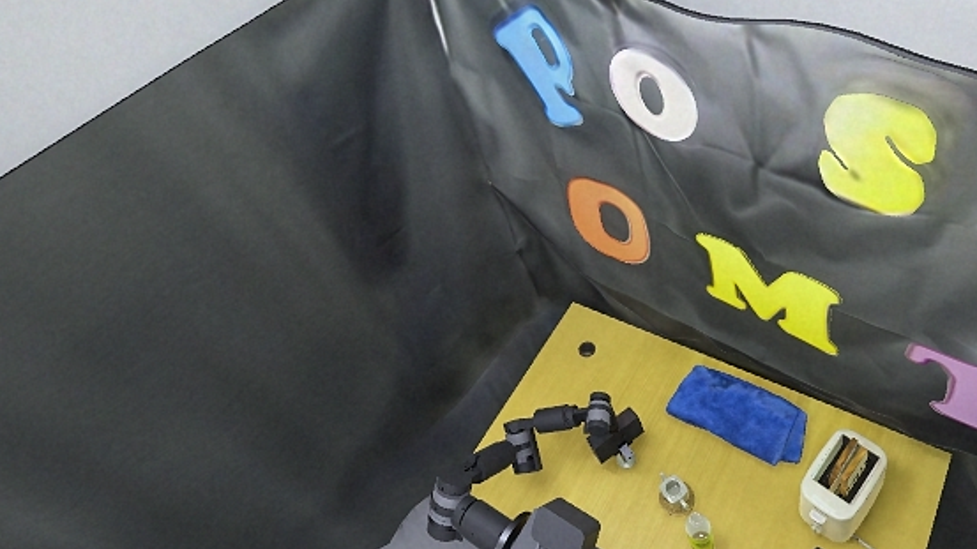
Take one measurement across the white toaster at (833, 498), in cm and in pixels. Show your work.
Physical size ~ 27.1 cm
Endpoints: (814, 531), (869, 439)
Size in the image = sqrt((869 - 814)**2 + (531 - 439)**2) = 107 px
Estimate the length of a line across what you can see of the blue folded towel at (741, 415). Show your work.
Physical size ~ 19.0 cm
Endpoints: (729, 442), (756, 386)
Size in the image = sqrt((756 - 729)**2 + (442 - 386)**2) = 62 px
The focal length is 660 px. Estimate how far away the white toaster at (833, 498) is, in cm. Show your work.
Distance from the camera = focal length * physical size / size in the image = 660 * 27.1 / 107 = 167.2 cm
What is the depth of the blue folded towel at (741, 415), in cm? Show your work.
Distance from the camera = focal length * physical size / size in the image = 660 * 19.0 / 62 = 202.3 cm
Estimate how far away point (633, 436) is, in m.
1.92
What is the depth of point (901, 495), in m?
1.74
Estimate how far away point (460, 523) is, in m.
1.62
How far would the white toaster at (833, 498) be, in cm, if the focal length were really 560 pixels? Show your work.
Distance from the camera = focal length * physical size / size in the image = 560 * 27.1 / 107 = 141.8 cm
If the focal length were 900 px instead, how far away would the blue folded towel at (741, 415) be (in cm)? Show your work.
Distance from the camera = focal length * physical size / size in the image = 900 * 19.0 / 62 = 275.8 cm
